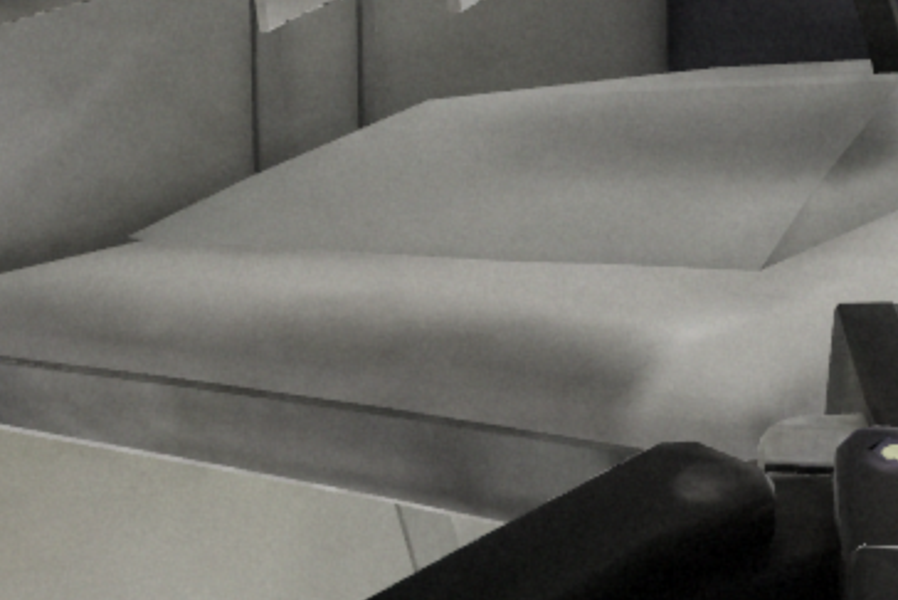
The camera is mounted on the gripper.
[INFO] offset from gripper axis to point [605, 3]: 3.9 centimetres to the left, then 1.9 centimetres down
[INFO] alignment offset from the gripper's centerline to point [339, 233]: 9.5 centimetres to the left, then 3.0 centimetres down
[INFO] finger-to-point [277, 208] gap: 20.4 centimetres
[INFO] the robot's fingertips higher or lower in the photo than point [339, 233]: lower
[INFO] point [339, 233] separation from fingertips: 16.8 centimetres
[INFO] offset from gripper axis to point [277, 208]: 11.7 centimetres to the left, then 3.4 centimetres down
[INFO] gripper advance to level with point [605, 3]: 36.3 centimetres
